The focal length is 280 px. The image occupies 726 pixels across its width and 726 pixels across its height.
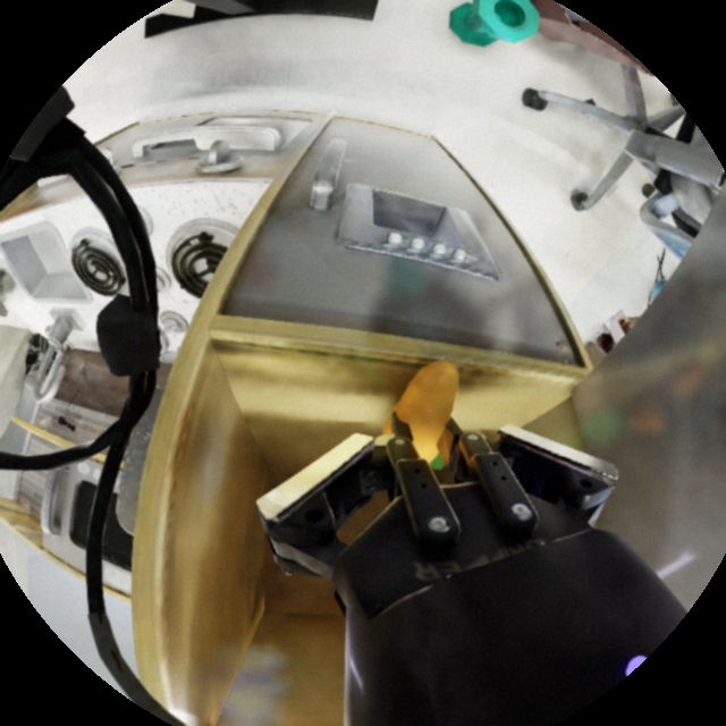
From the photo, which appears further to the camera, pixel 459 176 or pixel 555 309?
pixel 459 176

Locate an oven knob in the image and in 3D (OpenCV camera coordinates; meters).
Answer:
(222, 153), at (-0.154, -0.230, 0.224)

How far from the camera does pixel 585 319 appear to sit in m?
1.156

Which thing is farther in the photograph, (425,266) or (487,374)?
(425,266)

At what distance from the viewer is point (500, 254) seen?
0.239 metres

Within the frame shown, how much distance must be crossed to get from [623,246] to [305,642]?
1522 millimetres

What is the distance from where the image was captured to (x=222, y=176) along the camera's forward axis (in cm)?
22.7

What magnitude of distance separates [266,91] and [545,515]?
2.937ft

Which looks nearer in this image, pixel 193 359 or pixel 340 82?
pixel 193 359

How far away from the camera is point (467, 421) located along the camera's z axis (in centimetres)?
22.3

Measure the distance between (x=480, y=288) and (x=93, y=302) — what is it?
1.918 feet

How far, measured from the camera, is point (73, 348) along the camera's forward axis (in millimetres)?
441

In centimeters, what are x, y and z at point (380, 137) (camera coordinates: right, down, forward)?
(3.4, -43.9, 42.8)

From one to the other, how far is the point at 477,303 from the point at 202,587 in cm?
25.2

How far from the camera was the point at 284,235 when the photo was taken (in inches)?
7.28

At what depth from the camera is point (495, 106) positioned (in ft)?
1.535

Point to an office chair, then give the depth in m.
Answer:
(540, 98), 0.377 m

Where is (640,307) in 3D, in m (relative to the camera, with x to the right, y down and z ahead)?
(1.564, -0.310, 1.022)

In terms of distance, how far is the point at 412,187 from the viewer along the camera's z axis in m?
0.285
